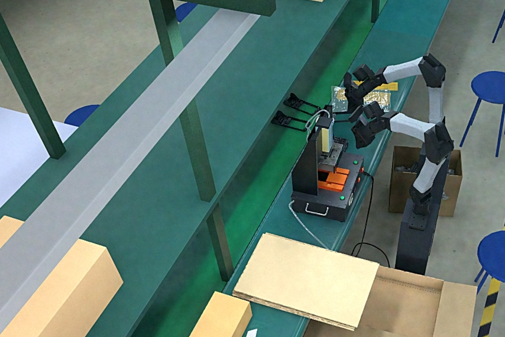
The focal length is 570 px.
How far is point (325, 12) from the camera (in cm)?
264.8
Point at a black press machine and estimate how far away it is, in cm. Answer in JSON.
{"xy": [313, 173], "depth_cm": 228.1}
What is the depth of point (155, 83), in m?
1.139
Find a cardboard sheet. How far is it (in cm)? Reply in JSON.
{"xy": [306, 274], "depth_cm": 219.8}
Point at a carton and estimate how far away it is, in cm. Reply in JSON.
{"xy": [212, 332], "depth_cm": 197.9}
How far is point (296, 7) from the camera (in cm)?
267.9
